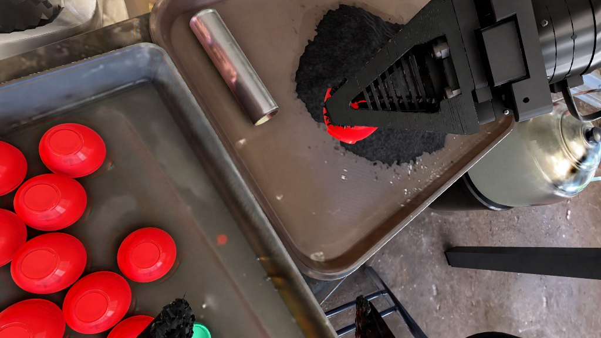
[request] How much greater is the camera distance to the black stool seen at 389,297 than to the spot at pixel 202,294? A rough figure will do.
[reply] by 0.43 m
[request] What is the direct line distance between the black stool seen at 389,297 and the metal tube seen at 220,53? A rough figure will do.
[reply] It comes to 0.61 m.
[request] How far back from the lens is the red container seen at 56,146? A rough figure will do.
[reply] Estimated at 0.22 m.
[request] Guess how far the spot at pixel 445,93 is from the lens. A rough figure will do.
[reply] 0.15 m or so.
[request] depth of the metal tube seen at 220,53
A rough figure will do.
[reply] Somewhere near 0.28 m.
